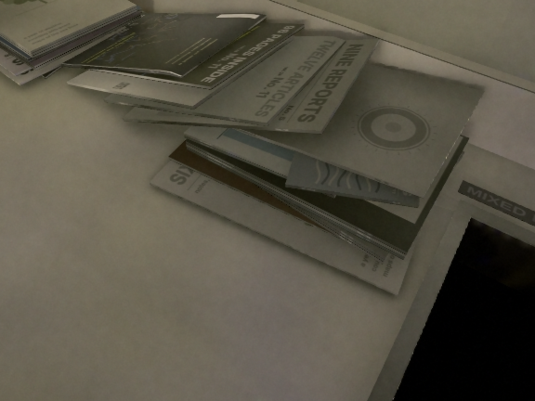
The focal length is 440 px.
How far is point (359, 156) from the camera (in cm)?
47.4
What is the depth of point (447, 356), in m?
0.844
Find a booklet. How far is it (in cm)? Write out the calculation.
Position in the image: (332, 176)
Edge pixels: (289, 169), (418, 205)
Size in the image = √((418 − 289)² + (205 − 169)²) = 134 px
Physical size ≈ 13.7 cm
Depth = focal length × physical size / size in the image = 440 × 13.7 / 134 = 45.0 cm
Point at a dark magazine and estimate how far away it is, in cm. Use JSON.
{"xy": [188, 50], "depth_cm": 59.4}
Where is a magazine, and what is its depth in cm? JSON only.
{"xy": [325, 97], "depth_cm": 49.2}
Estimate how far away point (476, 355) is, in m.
0.796
